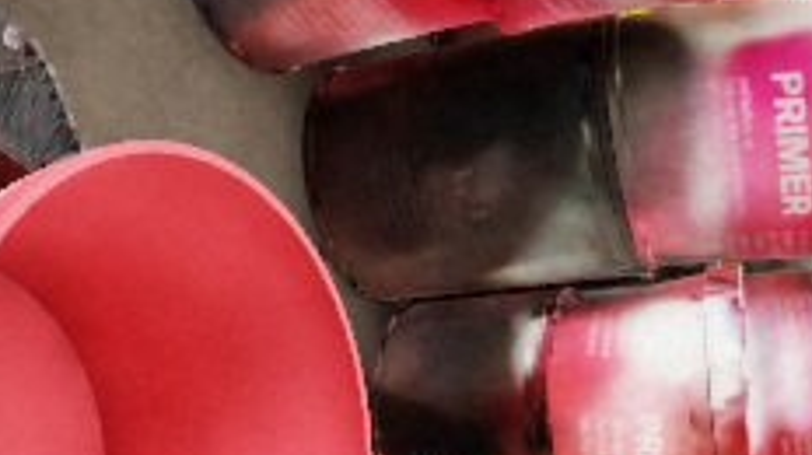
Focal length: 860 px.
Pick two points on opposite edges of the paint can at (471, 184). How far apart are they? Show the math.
Physical span ≈ 10.0 cm
Endpoints: (445, 45), (492, 289)
Span in the image = √((492 - 445)² + (289 - 45)²) = 248 px
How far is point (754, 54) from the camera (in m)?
0.256
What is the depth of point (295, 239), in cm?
17.2
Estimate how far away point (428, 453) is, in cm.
34.8
